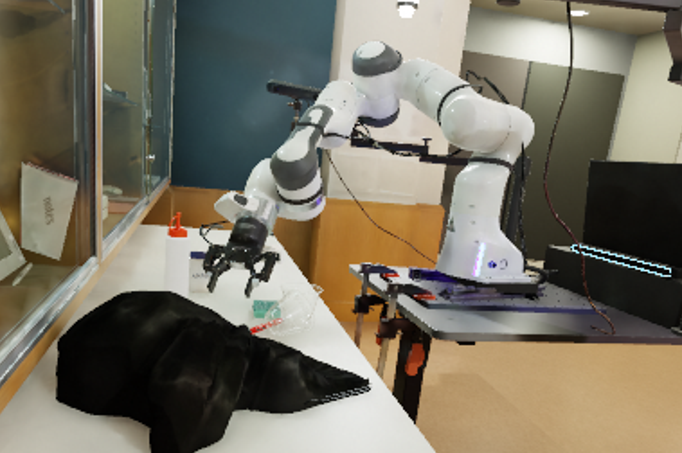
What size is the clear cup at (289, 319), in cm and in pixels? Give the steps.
True size ~ 10.1 cm
Edge pixels: (273, 335), (309, 300)
Apparent size = sqrt((309 - 273)**2 + (335 - 300)**2) = 50 px
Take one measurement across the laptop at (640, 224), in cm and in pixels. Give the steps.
True size ~ 24.6 cm
Edge pixels: (635, 267), (649, 162)
Apparent size = sqrt((649 - 635)**2 + (267 - 162)**2) = 106 px
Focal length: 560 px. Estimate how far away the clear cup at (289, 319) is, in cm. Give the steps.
Distance = focal length * true size / apparent size = 560 * 10.1 / 50 = 113.1 cm
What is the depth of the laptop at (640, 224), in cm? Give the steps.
Distance = focal length * true size / apparent size = 560 * 24.6 / 106 = 130.0 cm
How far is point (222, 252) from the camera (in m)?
1.16
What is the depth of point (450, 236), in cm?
127.2
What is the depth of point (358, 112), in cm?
138.2
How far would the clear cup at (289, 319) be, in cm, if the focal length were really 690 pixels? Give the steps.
Distance = focal length * true size / apparent size = 690 * 10.1 / 50 = 139.4 cm
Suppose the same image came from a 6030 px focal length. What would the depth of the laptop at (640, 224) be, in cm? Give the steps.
Distance = focal length * true size / apparent size = 6030 * 24.6 / 106 = 1399.4 cm
